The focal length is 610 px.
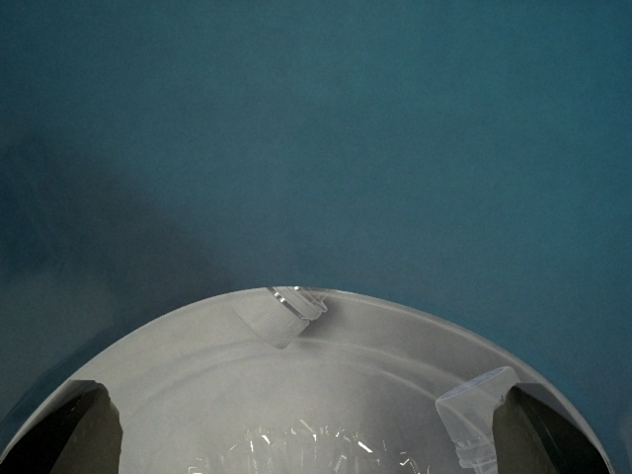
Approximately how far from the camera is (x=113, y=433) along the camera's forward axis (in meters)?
0.091

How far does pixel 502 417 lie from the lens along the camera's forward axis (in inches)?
3.64

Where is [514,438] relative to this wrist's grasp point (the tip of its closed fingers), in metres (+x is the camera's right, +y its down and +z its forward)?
(0.030, -0.005, -0.012)

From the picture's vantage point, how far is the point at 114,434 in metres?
0.092

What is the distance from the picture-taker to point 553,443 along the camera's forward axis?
3.07 inches

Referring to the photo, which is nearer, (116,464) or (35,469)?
(35,469)

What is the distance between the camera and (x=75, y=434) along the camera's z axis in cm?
7.9

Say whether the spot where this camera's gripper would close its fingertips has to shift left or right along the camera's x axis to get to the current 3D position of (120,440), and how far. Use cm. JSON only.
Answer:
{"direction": "left", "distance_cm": 2.9}

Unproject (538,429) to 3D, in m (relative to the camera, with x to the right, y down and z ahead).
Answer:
(0.029, 0.025, 0.080)

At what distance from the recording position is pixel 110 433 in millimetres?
90

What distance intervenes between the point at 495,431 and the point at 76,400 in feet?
0.206

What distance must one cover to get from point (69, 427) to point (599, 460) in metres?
0.067

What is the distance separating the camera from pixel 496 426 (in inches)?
3.75

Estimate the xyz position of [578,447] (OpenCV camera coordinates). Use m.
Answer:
(0.033, 0.027, 0.078)

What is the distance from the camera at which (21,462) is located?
75 millimetres

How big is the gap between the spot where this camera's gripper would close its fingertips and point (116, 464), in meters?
0.030

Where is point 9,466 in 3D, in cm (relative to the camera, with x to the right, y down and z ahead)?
(-3.7, 2.8, 7.4)

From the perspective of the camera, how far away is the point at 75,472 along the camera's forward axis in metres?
0.079
